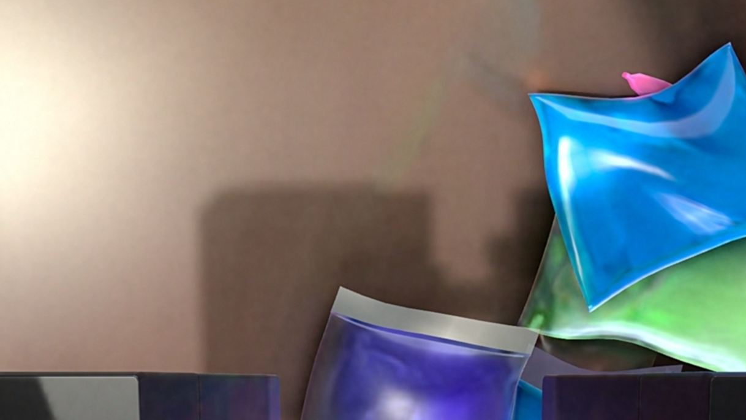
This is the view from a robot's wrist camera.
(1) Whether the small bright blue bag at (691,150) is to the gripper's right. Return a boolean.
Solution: True
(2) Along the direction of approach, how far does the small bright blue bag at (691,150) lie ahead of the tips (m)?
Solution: 0.035 metres
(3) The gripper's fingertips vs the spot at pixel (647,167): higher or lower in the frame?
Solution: Lower
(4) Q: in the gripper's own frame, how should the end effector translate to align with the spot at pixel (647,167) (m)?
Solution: Right: 0.059 metres; up: 0.044 metres
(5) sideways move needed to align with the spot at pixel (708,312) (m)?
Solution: Right: 0.078 metres
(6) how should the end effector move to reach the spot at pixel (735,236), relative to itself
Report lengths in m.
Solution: Right: 0.084 metres; up: 0.026 metres; forward: 0.042 metres
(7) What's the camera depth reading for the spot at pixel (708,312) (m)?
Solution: 0.214 metres
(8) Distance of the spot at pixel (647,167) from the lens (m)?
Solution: 0.203 metres
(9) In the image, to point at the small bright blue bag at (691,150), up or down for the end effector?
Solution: Up
